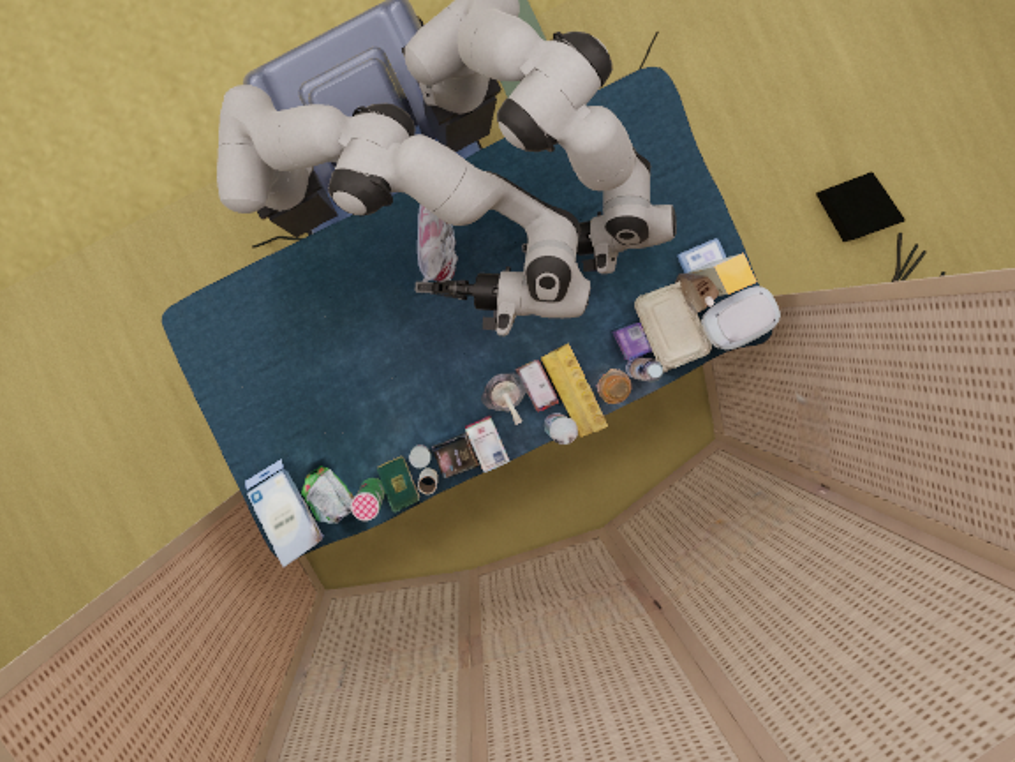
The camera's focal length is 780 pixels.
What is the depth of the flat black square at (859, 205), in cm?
251.8
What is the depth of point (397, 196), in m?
1.950
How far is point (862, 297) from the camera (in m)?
1.559
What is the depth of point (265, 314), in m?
1.987
